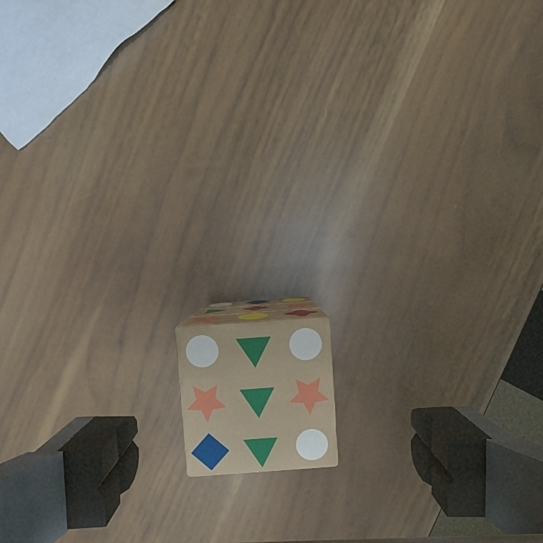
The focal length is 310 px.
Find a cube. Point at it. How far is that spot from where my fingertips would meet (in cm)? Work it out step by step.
Where the fingertips would meet: pixel (274, 433), depth ≈ 8.6 cm
Cube: pixel (233, 397), depth ≈ 11.0 cm
Ahead = object depth - fingertip depth = 11.0 - 8.6 = 2.4 cm
Right of the fingertips ≈ -1.4 cm
Down from the fingertips ≈ 0.0 cm
Straight-line distance = √(ahead² + right² + down²) = √(2.4² + (-1.4)² + 0.0²) = 2.8 cm
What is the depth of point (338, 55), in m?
0.160
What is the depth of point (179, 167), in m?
0.162
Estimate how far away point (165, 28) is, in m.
0.158
